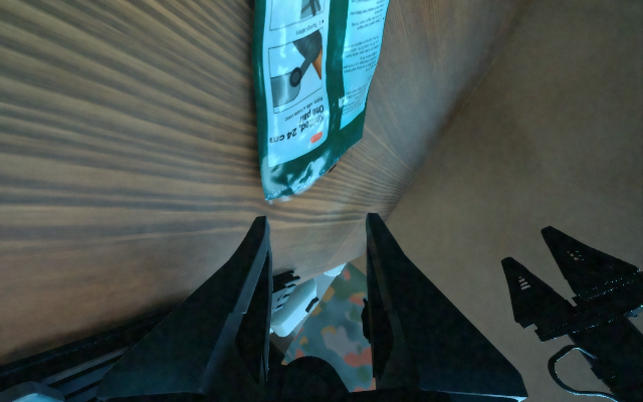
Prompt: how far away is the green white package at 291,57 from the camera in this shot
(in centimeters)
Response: About 17 cm.

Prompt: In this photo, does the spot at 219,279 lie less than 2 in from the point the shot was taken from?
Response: No.

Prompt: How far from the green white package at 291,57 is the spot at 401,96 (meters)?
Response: About 0.24 m.

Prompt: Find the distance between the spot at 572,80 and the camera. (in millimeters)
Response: About 614 mm.

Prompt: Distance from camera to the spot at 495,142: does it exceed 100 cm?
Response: No.

